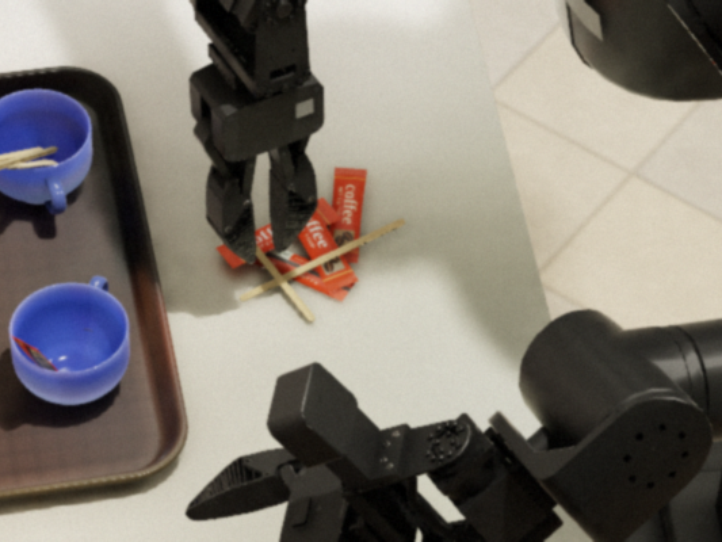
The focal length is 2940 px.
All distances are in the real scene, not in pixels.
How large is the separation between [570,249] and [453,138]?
92.3 cm

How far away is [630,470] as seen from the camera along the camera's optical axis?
1723 millimetres

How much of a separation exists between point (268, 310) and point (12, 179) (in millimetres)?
217

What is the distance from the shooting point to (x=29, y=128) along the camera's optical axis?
7.498ft

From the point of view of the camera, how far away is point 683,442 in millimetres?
1728

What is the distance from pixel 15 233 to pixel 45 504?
257 mm

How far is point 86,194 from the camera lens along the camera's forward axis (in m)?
2.275

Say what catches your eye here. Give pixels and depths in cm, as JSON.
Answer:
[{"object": "stirrer", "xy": [295, 300], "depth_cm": 220.4}, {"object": "blue cup", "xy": [64, 324], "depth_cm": 215.8}, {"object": "coffee sachet", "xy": [309, 277], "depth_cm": 222.3}]

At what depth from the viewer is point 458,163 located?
2.312m

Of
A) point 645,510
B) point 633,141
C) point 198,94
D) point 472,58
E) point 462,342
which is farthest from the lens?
point 633,141

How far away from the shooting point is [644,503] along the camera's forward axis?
174.0cm

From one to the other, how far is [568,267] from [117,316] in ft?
3.803

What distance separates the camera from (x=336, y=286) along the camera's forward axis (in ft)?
7.269

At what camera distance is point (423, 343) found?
2190 mm

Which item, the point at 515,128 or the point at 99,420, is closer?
the point at 99,420

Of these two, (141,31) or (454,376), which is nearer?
(454,376)

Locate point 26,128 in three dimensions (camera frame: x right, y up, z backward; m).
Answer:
(-0.260, 0.111, -2.285)

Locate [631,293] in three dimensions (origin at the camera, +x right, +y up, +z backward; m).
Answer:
(0.294, -0.024, -3.196)
